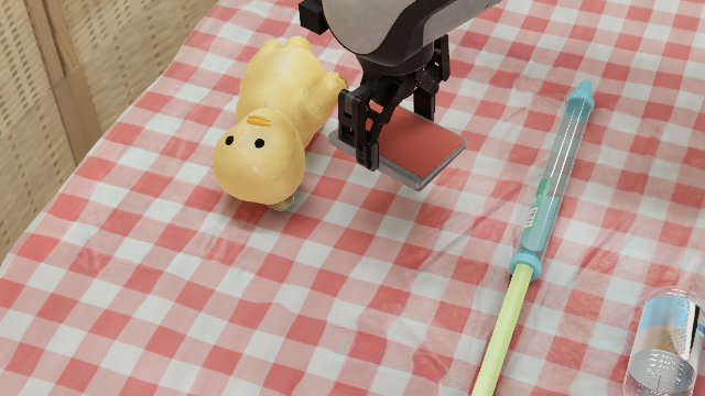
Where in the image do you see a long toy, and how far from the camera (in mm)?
(539, 216), 1115 mm

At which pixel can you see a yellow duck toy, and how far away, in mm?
(267, 173), 1117 mm

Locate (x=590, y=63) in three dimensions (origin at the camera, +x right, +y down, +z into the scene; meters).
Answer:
(0.291, -0.165, 1.338)

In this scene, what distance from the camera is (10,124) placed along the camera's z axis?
1437 mm

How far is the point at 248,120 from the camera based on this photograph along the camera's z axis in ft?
3.700

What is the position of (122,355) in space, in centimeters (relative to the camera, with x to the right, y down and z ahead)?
(-22.0, 15.1, 104.8)

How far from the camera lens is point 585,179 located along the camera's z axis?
119.3 cm

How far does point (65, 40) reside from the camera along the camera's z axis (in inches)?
58.52

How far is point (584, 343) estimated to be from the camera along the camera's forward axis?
1.035 metres

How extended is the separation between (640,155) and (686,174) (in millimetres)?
55

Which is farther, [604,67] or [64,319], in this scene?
[604,67]

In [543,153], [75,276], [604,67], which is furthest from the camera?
[604,67]

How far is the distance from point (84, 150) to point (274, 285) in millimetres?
614

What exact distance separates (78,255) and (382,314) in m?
0.328

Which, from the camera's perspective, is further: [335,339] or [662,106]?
[662,106]

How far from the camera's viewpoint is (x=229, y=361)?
103.8 centimetres

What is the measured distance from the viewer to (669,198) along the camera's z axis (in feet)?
3.829

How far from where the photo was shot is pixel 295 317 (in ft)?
3.520

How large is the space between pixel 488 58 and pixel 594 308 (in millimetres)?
407
